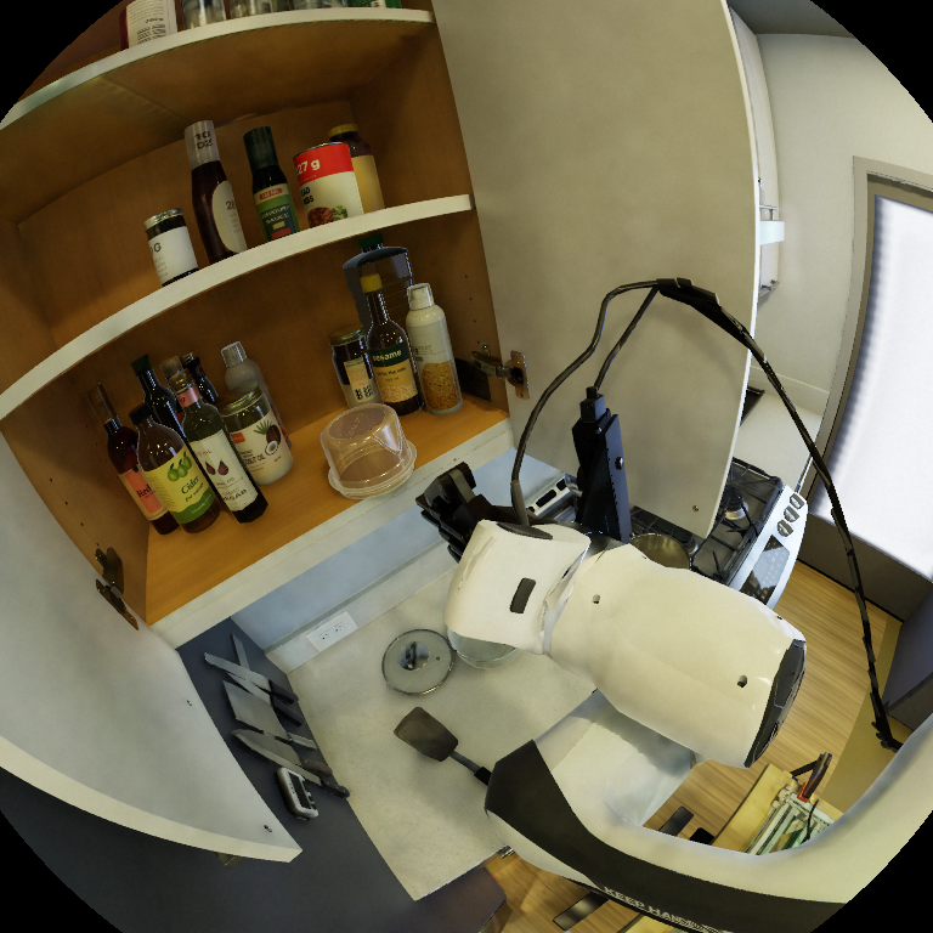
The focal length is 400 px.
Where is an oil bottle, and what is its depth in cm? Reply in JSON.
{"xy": [391, 348], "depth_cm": 54.8}
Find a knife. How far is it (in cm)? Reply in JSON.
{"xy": [288, 695], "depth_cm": 70.9}
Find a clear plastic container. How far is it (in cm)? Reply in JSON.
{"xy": [356, 470], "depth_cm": 44.3}
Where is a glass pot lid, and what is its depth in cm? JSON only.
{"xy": [429, 655], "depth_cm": 83.0}
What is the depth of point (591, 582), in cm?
19.8
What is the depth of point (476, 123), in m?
0.313
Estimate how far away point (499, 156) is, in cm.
32.3
